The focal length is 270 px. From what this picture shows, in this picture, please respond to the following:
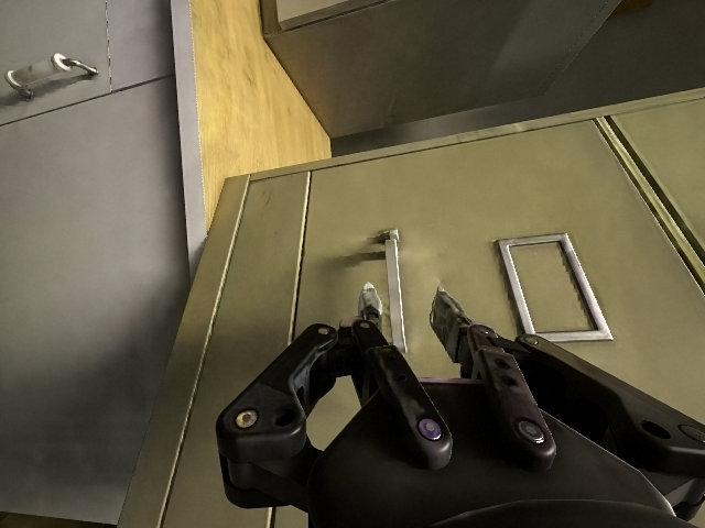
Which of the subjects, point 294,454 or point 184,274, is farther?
point 184,274

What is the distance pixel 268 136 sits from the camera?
0.51 m

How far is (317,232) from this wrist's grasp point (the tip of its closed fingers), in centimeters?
14.5

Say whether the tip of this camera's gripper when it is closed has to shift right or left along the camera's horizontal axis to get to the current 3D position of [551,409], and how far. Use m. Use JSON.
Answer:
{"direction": "right", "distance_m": 0.048}

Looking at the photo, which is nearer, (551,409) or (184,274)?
(551,409)

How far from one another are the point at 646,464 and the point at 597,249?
197mm

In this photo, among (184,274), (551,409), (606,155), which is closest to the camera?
(551,409)

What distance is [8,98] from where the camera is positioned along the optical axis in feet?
1.45

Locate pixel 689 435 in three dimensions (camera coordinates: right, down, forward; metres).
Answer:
(0.090, 0.046, 0.073)

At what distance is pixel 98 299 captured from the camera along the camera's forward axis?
1.284 ft

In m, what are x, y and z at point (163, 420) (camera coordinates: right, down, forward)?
(-0.162, 0.134, 0.234)

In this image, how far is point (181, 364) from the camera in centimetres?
25.5

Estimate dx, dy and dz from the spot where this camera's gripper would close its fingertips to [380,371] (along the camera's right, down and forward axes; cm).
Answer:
(-2.3, 1.0, -9.0)

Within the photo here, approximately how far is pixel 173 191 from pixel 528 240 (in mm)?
421

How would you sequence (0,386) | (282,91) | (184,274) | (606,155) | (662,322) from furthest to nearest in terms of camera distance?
(282,91) > (0,386) > (184,274) > (606,155) > (662,322)

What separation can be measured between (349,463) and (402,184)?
27.2cm

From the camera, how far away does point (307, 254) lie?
28.2 centimetres

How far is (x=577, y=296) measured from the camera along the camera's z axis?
205 millimetres

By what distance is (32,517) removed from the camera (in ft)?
2.12

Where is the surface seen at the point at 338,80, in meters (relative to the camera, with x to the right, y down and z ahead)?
(-0.034, -0.453, 0.675)

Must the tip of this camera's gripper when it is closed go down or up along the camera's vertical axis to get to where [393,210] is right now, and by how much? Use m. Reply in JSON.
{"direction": "up", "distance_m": 0.080}

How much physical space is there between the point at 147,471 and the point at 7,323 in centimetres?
43.8

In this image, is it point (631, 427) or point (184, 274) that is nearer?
point (631, 427)

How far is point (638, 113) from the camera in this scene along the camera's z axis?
26.8cm

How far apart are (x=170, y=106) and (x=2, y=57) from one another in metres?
0.35

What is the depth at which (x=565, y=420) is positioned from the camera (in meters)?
0.10

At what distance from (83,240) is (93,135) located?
0.505 feet
